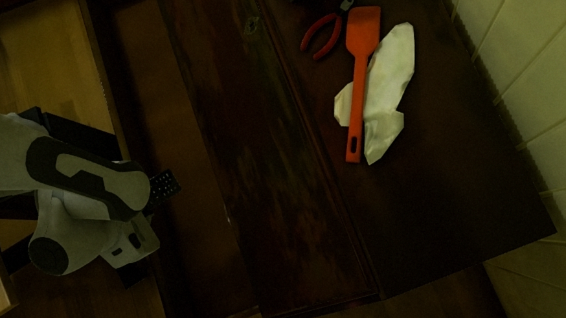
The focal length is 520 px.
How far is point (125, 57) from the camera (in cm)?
148.8
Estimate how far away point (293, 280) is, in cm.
92.0
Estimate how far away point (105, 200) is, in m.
0.78
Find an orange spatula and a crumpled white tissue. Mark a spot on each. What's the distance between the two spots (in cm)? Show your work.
Orange spatula: at (360, 21), depth ≈ 85.9 cm
Crumpled white tissue: at (385, 94), depth ≈ 82.5 cm
Offset across the image ≈ 12.7 cm
Depth offset = 85.9 − 82.5 = 3.4 cm
Total distance = √(offset across the image² + depth offset²) = √(12.7² + 3.4²) = 13.1 cm
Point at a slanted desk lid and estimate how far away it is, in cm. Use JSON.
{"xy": [214, 39], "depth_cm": 102.8}
